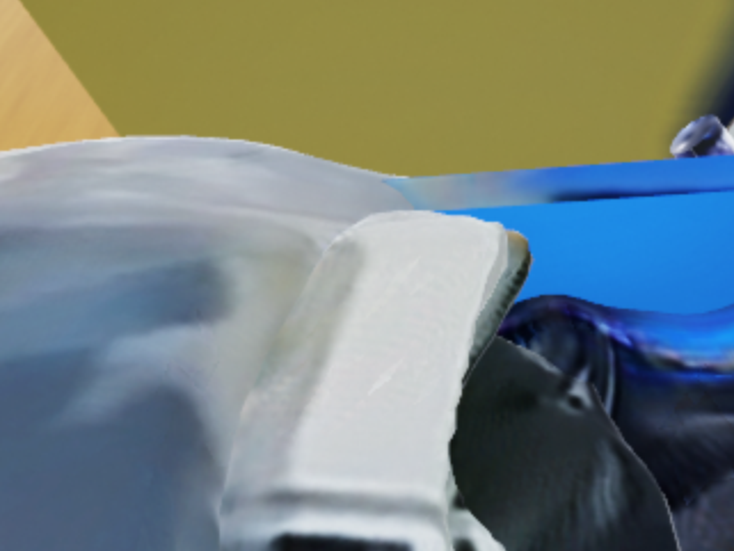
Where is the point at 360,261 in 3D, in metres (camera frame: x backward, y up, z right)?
(-0.081, 0.001, -0.001)

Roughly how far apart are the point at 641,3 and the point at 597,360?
10.8 centimetres

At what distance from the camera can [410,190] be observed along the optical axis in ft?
0.36

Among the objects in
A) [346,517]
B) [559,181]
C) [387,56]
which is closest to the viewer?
[346,517]

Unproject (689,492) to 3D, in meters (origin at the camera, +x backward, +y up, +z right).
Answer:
(-0.092, -0.050, 0.075)

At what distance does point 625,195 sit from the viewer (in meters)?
0.10

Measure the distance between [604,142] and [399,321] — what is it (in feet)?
0.49

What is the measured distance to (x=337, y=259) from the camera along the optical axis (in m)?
0.08

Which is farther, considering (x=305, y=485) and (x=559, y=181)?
(x=559, y=181)

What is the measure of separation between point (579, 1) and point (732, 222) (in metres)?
0.08

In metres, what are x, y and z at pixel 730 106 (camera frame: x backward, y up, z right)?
(-0.163, 0.055, 0.126)

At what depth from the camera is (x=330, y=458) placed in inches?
2.81

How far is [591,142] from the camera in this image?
185mm

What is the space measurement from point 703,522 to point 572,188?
81mm

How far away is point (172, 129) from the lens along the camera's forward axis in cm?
22.1

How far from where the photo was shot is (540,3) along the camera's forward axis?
0.503ft

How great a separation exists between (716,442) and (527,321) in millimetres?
53

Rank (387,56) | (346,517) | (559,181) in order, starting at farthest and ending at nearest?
(387,56) → (559,181) → (346,517)

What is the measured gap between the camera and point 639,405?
10.9 cm

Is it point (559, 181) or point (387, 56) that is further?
point (387, 56)

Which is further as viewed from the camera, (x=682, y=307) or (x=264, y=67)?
(x=264, y=67)

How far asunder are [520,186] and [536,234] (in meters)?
0.01

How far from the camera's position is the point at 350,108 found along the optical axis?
0.20m
